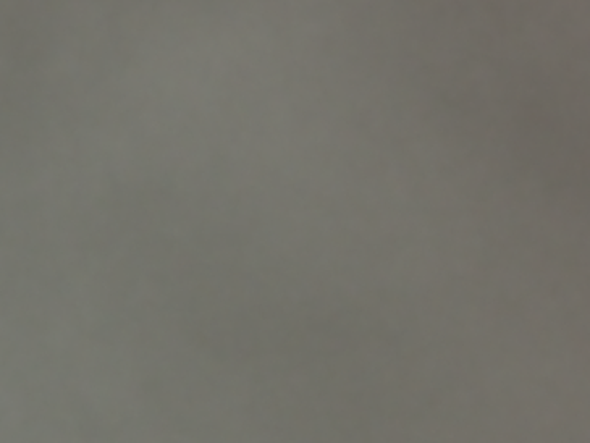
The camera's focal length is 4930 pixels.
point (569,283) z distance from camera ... 84.5 cm.
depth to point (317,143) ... 86.1 cm.
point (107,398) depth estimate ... 83.1 cm.
